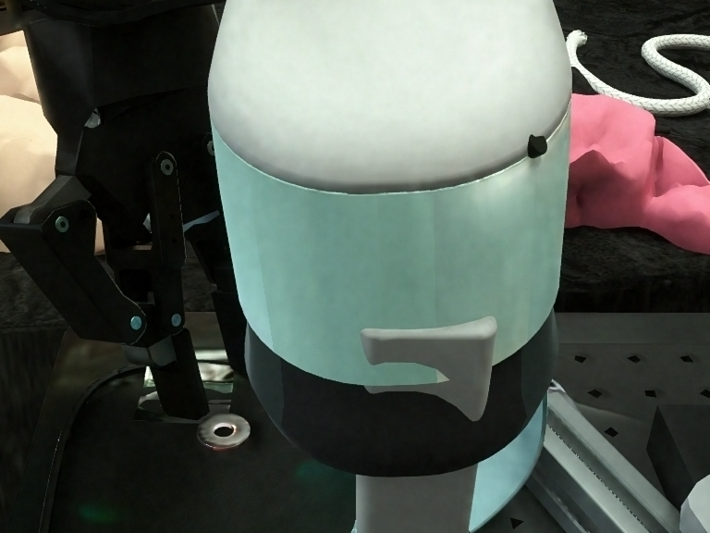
depth at the washer at (206, 434):
425 mm
lens-to-white rope at (654, 43) distance:
947 mm
camera depth of the surface at (207, 150):
387 mm
estimated 3D distance, the surface at (359, 464) to the washer at (206, 434):
179 mm
the surface at (173, 141) depth value:
382 mm
depth of the surface at (118, 40):
342 mm
